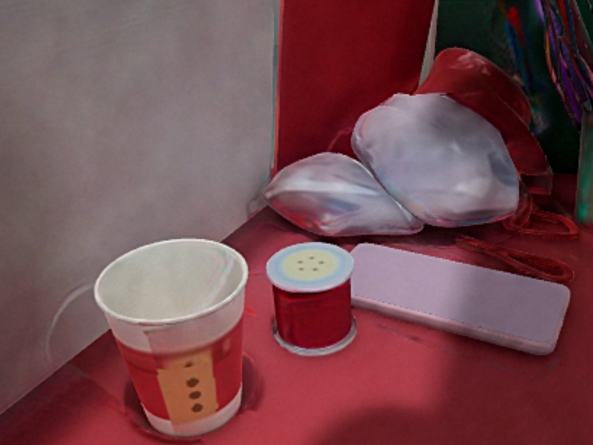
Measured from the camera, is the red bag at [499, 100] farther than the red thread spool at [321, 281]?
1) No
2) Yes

2)

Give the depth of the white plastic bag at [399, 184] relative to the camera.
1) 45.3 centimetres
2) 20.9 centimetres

1)

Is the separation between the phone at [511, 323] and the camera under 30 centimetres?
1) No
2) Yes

1)

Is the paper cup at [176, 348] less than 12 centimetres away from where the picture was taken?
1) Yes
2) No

2)

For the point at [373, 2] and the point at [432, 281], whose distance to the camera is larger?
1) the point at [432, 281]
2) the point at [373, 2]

2)

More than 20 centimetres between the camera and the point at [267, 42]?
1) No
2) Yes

2)

